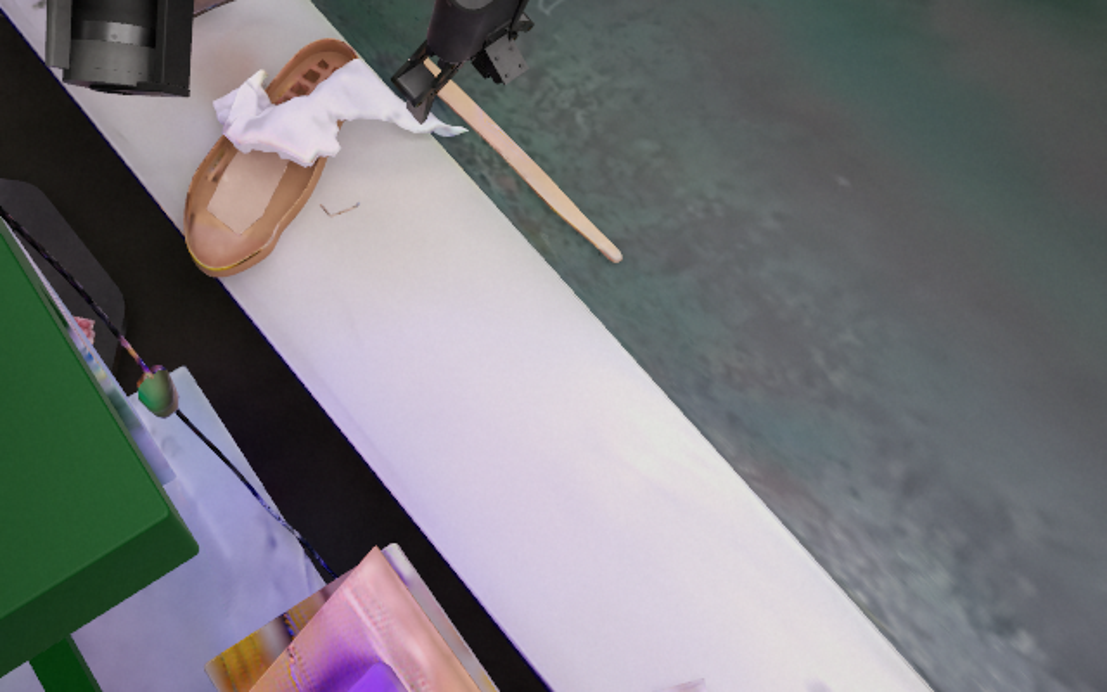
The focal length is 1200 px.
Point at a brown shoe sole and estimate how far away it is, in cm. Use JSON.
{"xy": [241, 196], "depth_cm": 110.8}
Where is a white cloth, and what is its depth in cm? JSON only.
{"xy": [360, 90], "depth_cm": 113.1}
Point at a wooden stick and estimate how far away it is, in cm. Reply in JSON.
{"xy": [478, 120], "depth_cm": 122.3}
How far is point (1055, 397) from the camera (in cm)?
115.6
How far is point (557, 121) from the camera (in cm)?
123.7
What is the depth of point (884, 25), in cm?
131.9
